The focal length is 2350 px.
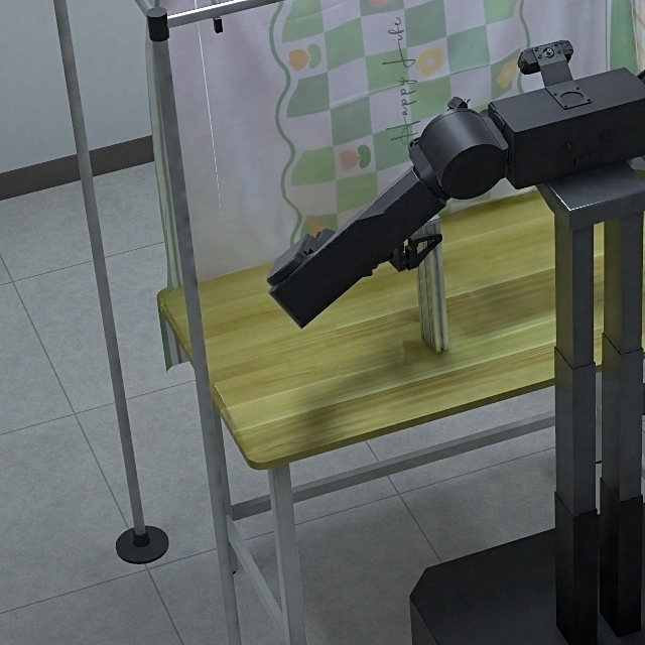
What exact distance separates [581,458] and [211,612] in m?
1.137

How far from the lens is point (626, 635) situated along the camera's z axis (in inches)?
180.84

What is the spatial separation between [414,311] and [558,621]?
2.198 feet

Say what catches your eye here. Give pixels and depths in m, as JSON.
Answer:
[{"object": "silver aluminium post", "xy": [429, 308], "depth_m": 4.515}]

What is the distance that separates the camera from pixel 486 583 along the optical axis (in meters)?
4.739

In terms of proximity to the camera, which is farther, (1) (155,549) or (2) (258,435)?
(1) (155,549)

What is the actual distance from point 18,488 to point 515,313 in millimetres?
1419

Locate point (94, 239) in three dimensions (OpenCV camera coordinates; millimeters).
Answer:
(-461, -168, 4754)

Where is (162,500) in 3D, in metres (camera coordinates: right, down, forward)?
(-0.366, 0.408, 5.390)

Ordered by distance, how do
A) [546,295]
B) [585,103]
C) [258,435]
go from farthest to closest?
[546,295]
[258,435]
[585,103]

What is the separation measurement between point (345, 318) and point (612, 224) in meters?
0.776

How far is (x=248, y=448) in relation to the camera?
436.0 centimetres

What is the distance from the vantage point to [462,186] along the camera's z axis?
3981 millimetres

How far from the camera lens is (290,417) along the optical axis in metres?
4.425

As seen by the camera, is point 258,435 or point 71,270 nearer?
point 258,435

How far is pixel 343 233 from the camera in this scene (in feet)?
13.142

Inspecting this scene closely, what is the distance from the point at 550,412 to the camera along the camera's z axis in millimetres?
5274

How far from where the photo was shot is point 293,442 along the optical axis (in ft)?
14.320
